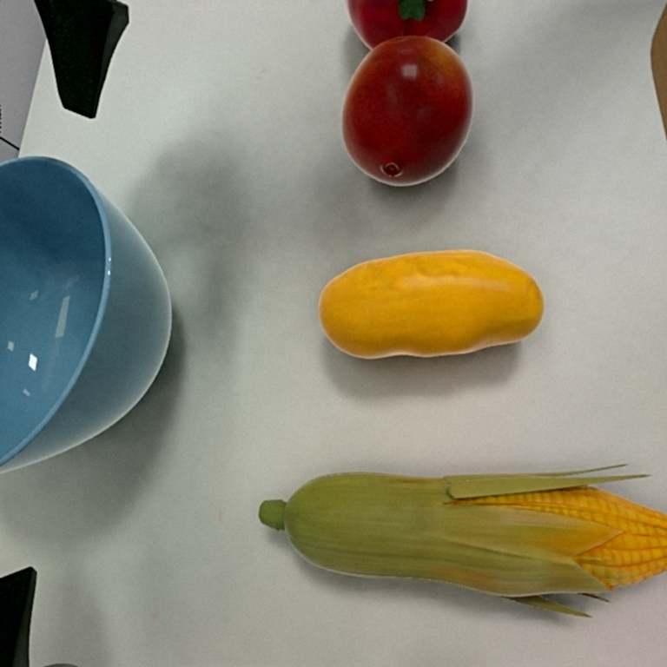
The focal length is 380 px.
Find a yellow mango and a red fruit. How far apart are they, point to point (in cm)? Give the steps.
Yellow mango: pixel (380, 300), depth ~ 19.0 cm
Red fruit: pixel (425, 98), depth ~ 19.7 cm
Difference across the image ~ 10.8 cm
Depth difference = 19.7 - 19.0 = 0.7 cm
Distance = sqrt(difference across the image**2 + depth difference**2) = sqrt(10.8**2 + 0.7**2) = 10.8 cm
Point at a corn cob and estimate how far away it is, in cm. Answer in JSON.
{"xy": [491, 548], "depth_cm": 15.9}
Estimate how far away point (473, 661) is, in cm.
19.4
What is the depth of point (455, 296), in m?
0.184
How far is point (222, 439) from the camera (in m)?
0.266
